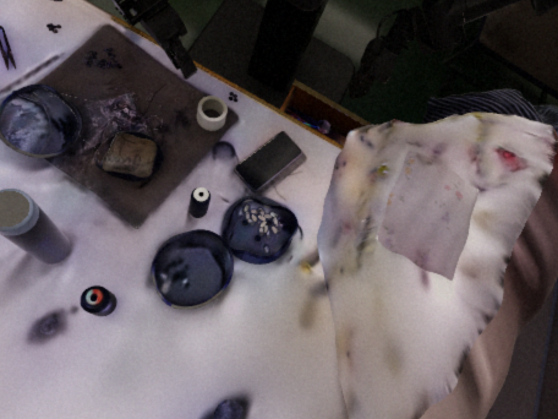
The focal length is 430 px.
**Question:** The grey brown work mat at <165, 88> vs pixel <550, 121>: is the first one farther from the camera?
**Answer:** No

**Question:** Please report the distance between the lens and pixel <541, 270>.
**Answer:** 90.1 centimeters

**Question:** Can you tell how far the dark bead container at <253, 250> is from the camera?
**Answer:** 95.0 centimeters

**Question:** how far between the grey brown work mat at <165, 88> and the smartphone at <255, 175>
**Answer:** 28.6 centimeters

